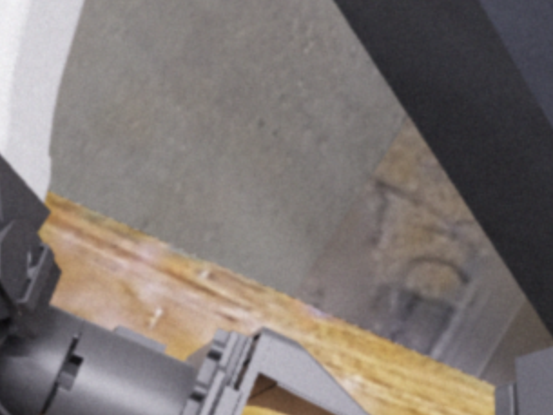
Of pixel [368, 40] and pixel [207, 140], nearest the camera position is pixel [368, 40].
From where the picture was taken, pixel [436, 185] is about two hundred sixty-seven centimetres away.
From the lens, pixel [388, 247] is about two hundred sixty-five centimetres away.
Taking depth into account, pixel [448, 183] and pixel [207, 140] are twenty-seven centimetres apart.
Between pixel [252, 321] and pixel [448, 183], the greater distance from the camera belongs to pixel [448, 183].
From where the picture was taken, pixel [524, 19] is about one hundred seventy-five centimetres away.
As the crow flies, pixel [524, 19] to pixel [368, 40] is fourteen centimetres.
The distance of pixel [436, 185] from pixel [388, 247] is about seven centimetres.
